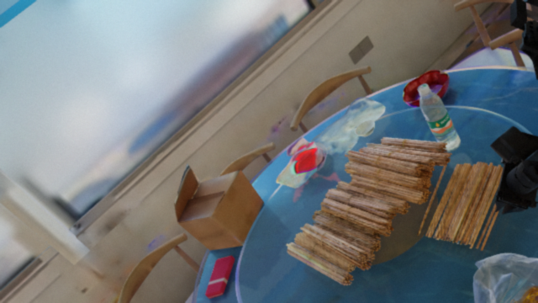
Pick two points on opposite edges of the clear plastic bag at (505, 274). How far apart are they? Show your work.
True span ≈ 8.7 cm
Endpoints: (505, 253), (505, 294)
Span in the image = 294 - 253 = 41 px
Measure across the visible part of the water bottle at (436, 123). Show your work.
True span ≈ 6.3 cm
Endpoints: (429, 127), (449, 117)
Span in the image = √((449 - 429)² + (127 - 117)²) = 22 px
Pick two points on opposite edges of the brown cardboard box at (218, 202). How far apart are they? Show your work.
True span ≈ 28.4 cm
Endpoints: (205, 245), (228, 173)
Span in the image = √((228 - 205)² + (245 - 173)²) = 76 px
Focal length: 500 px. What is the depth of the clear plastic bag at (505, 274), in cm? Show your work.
Depth = focal length × true span / span in the image = 500 × 8.7 / 41 = 106.1 cm
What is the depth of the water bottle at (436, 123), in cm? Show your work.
Depth = focal length × true span / span in the image = 500 × 6.3 / 22 = 143.2 cm
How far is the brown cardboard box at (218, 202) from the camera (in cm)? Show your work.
Depth = focal length × true span / span in the image = 500 × 28.4 / 76 = 186.8 cm
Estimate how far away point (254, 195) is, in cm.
189.7
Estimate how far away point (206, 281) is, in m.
1.78
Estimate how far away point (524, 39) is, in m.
1.19
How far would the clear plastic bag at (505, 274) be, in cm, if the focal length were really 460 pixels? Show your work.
Depth = focal length × true span / span in the image = 460 × 8.7 / 41 = 97.6 cm
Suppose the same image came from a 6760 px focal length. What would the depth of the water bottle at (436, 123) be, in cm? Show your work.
Depth = focal length × true span / span in the image = 6760 × 6.3 / 22 = 1935.8 cm
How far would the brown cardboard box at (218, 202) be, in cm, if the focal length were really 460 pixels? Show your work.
Depth = focal length × true span / span in the image = 460 × 28.4 / 76 = 171.9 cm
